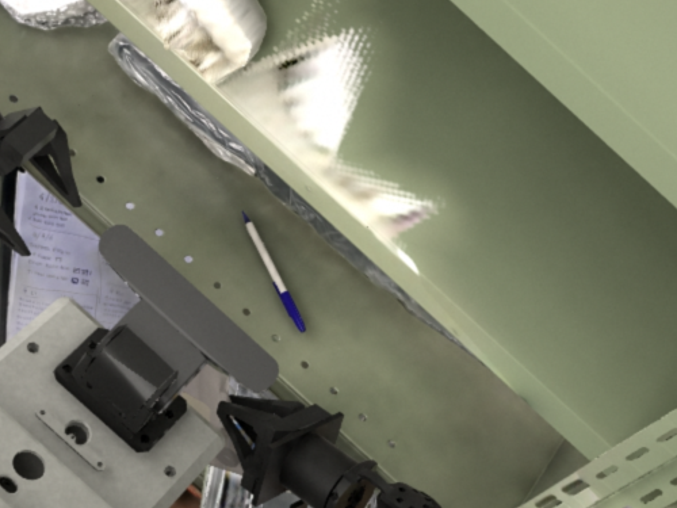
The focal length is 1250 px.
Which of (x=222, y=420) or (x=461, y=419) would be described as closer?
(x=222, y=420)

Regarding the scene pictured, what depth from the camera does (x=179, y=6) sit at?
108.8cm

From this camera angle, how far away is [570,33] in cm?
87.4

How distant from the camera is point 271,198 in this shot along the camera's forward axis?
135.8cm

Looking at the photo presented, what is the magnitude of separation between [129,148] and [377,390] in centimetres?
35.9

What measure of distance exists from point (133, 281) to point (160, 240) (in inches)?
11.84

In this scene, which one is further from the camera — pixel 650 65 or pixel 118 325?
pixel 118 325

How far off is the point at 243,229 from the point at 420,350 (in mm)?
229

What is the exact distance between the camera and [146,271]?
3.175 ft

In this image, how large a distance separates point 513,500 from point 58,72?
65.1 cm

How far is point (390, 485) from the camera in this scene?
3.491 ft

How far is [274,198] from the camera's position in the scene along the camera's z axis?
1360 millimetres

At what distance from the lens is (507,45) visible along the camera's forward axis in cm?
87.9

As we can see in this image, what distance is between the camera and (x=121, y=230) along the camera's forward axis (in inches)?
38.21

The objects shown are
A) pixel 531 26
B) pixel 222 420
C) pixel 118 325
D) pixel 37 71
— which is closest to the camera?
pixel 531 26

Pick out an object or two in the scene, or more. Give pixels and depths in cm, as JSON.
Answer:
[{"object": "blue white pen", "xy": [260, 245], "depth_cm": 130.5}]

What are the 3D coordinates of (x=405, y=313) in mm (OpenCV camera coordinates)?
(73, 65, 1357)

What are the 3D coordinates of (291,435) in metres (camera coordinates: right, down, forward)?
(-0.042, 0.161, 1.105)
